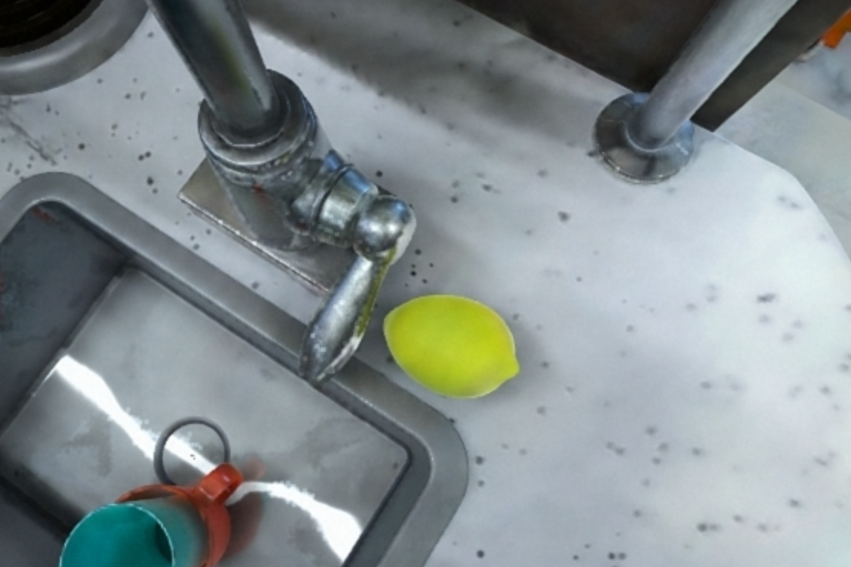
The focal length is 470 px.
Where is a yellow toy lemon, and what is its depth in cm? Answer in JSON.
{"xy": [437, 341], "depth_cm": 17.3}
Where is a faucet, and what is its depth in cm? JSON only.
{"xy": [225, 33], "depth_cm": 10.7}
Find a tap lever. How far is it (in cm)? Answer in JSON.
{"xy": [327, 341], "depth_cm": 17.2}
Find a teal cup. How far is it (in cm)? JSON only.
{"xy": [131, 553], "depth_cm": 23.6}
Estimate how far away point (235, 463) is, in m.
0.267
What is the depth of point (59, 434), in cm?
27.4
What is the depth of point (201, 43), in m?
0.106
